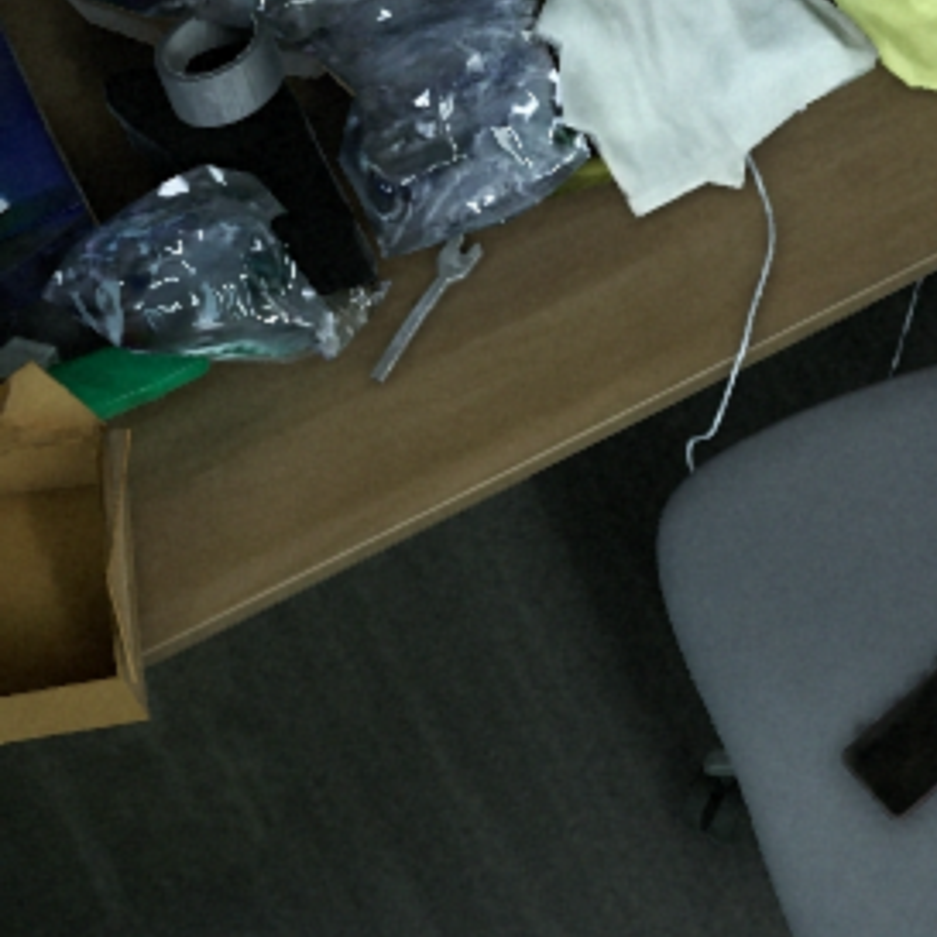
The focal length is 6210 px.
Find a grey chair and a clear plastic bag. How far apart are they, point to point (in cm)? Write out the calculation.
Grey chair: pixel (825, 557), depth ~ 497.1 cm
Clear plastic bag: pixel (451, 29), depth ~ 485.1 cm
Difference in the image plane ~ 50.5 cm
Depth difference = 497.1 - 485.1 = 12.0 cm
Distance = sqrt(difference in the image plane**2 + depth difference**2) = sqrt(50.5**2 + 12.0**2) = 51.9 cm
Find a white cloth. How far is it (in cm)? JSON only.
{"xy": [646, 25], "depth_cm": 489.3}
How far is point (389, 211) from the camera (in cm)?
485.2
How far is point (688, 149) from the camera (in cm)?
491.5
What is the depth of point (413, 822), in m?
5.485
